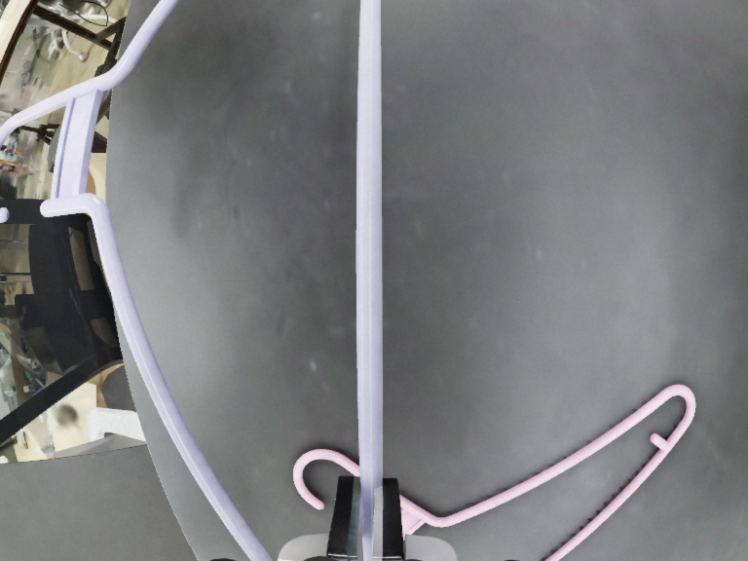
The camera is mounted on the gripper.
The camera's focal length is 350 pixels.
the pink hanger at x=411, y=512 depth ... 196 mm
the pink hanger at x=411, y=512 offset above or below gripper aim (wrist camera) ... down 84 mm
the pink hanger at x=411, y=512 left/right of gripper ... right
